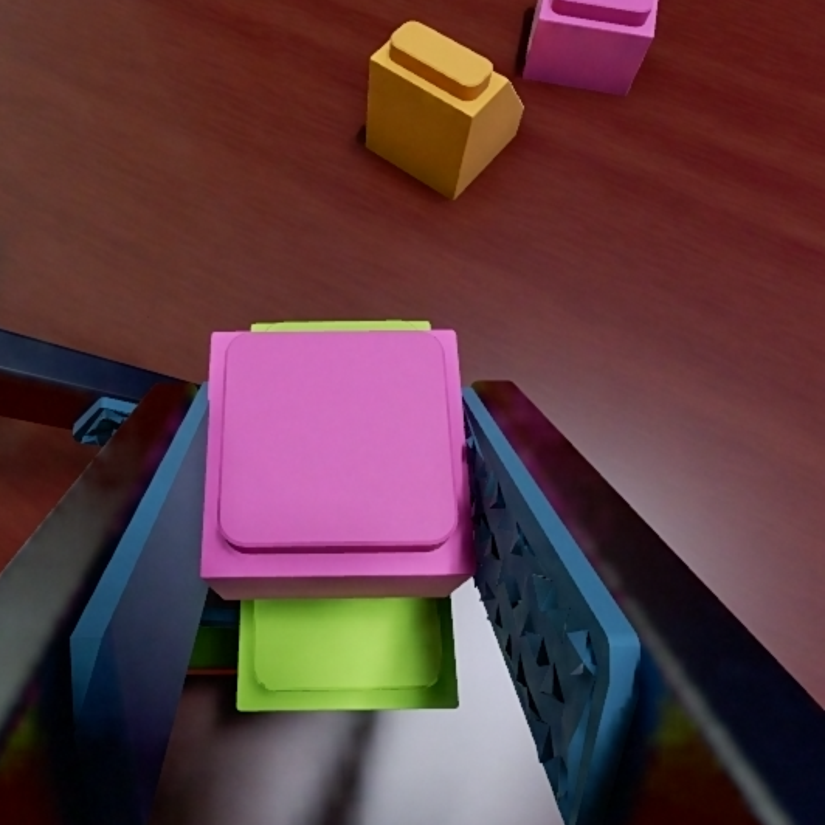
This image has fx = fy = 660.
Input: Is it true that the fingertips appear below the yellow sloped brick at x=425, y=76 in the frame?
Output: Yes.
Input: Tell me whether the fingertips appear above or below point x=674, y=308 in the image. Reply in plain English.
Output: In the image, the fingertips are below point x=674, y=308.
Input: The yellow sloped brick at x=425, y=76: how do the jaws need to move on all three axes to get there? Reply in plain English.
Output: About 2 cm to the right, 6 cm up and 10 cm forward.
